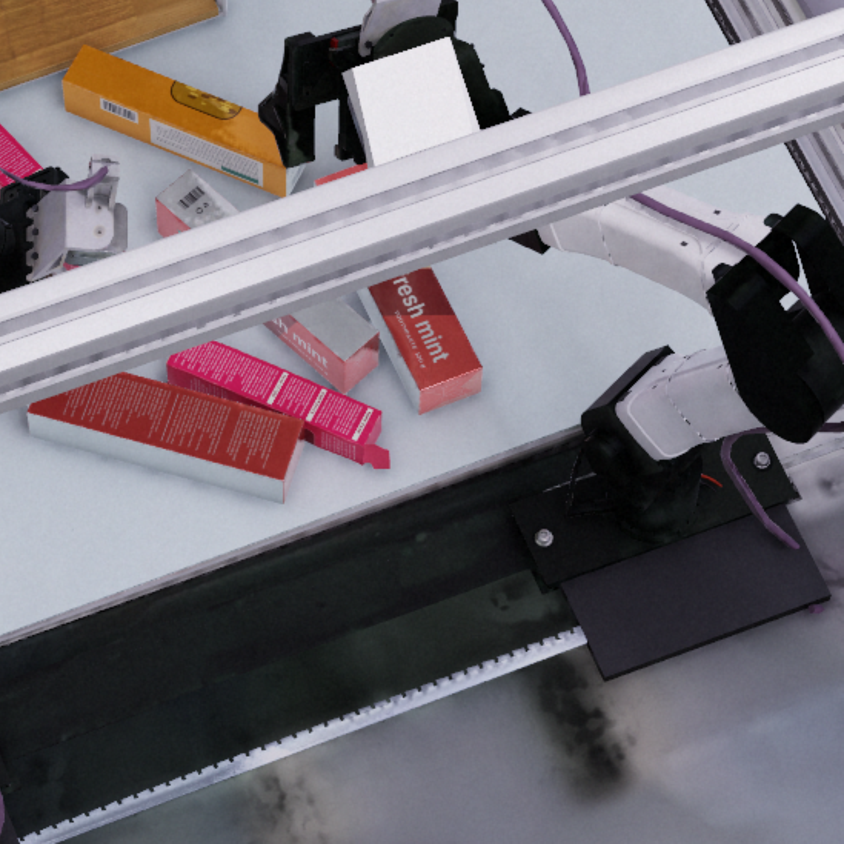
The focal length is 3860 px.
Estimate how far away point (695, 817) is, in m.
2.71
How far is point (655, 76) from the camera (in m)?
1.84
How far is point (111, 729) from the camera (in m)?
2.74
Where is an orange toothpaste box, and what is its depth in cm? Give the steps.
Pixel: (208, 126)
Edge pixels: (66, 73), (304, 168)
Apparent size = sqrt((304 - 66)**2 + (168 - 73)**2) = 256 px
Real size ~ 19.8 cm
Distance from the camera = focal length * real size / apparent size = 3860 * 19.8 / 256 = 298.5 cm
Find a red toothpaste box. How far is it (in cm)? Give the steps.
Pixel: (139, 412)
Edge pixels: (154, 470), (177, 386)
Apparent size = sqrt((177 - 154)**2 + (470 - 386)**2) = 87 px
Real size ~ 6.5 cm
Distance from the camera = focal length * real size / apparent size = 3860 * 6.5 / 87 = 288.4 cm
